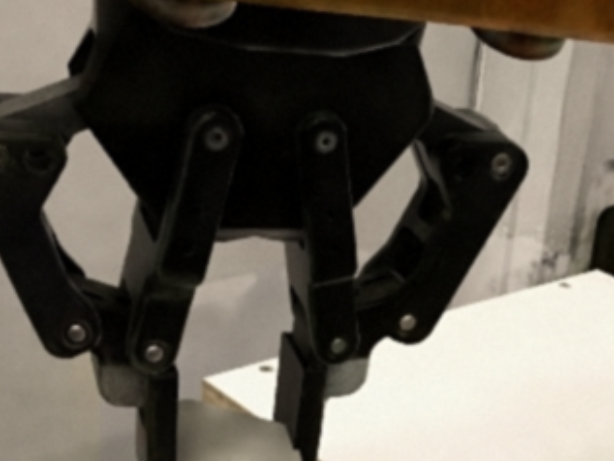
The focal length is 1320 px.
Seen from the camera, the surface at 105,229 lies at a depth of 138.7 cm.
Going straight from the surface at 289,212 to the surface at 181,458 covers 7.5 cm.
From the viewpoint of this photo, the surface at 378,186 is 158.8 cm away.
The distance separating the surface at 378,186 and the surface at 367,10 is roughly 137.3 cm.
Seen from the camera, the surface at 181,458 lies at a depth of 34.6 cm.
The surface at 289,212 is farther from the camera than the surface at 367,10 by 10.3 cm.
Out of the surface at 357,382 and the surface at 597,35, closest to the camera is the surface at 597,35.
